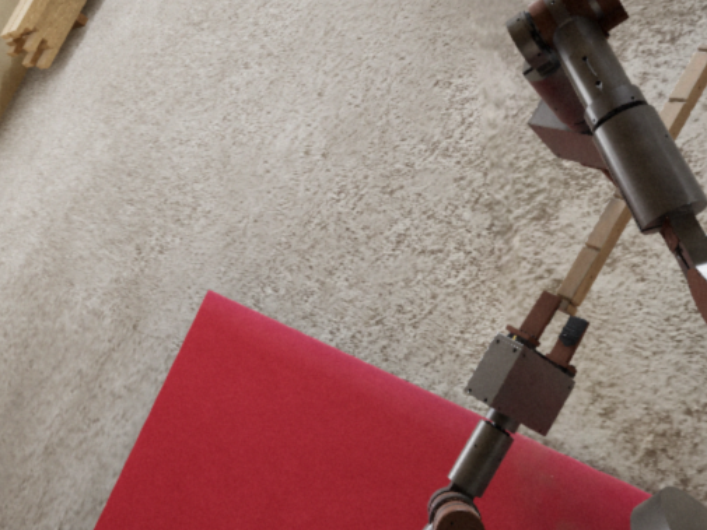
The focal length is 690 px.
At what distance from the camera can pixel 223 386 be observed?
2.003 meters

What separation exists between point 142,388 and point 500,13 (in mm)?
1616

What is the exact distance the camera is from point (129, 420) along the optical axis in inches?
88.96

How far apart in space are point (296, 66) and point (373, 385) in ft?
4.486

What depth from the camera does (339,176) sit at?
6.784 ft

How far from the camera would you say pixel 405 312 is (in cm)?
167.1

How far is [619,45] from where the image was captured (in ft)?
5.206

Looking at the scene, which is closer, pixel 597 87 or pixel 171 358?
pixel 597 87

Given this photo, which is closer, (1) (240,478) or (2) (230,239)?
(1) (240,478)

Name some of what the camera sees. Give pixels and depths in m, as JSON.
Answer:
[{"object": "pale wooden grooved rod", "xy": [608, 224], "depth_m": 0.871}]

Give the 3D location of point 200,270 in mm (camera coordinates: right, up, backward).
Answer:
(-525, -19, -2358)

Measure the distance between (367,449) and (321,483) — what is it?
14.9cm

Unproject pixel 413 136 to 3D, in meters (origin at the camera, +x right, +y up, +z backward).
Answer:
(0.167, 0.359, -1.924)

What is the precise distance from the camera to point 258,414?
6.084ft

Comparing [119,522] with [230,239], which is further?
[230,239]

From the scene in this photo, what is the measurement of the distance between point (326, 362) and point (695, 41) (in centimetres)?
111.2

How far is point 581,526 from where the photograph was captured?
3.929 ft

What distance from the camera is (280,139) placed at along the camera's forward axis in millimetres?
2376
